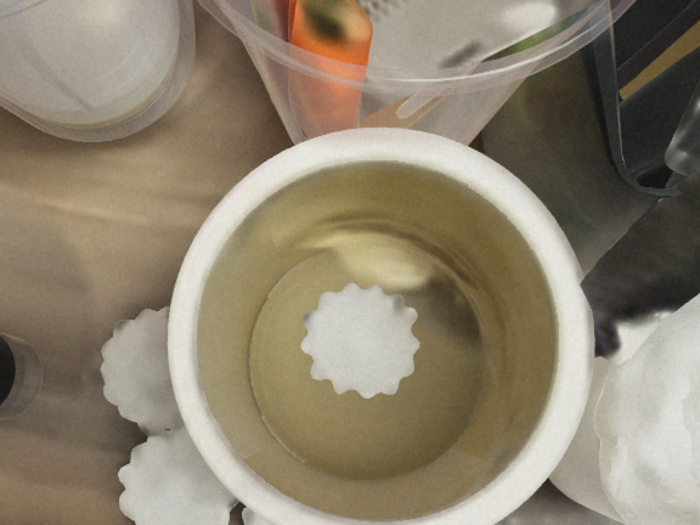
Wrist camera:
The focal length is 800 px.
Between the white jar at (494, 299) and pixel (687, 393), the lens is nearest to pixel (687, 393).
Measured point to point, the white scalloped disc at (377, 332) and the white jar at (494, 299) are 36mm apart.
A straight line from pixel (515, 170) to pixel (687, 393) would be 71mm long.
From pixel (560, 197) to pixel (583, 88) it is 29mm.
